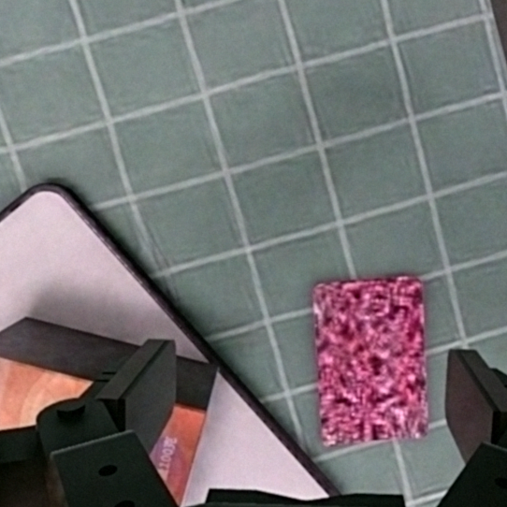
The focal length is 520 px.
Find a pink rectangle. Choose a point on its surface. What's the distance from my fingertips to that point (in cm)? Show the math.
Where the fingertips would meet: pixel (311, 373), depth ≈ 14.8 cm
Pink rectangle: pixel (380, 334), depth ≈ 26.3 cm
Ahead = object depth - fingertip depth = 26.3 - 14.8 = 11.5 cm
Right of the fingertips ≈ 3.3 cm
Down from the fingertips ≈ 2.0 cm
Total distance = sqrt(ahead^2 + right^2 + down^2) = sqrt(11.5^2 + 3.3^2 + 2.0^2) = 12.1 cm
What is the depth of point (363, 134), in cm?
25.6
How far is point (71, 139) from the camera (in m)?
0.247
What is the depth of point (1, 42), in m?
0.241
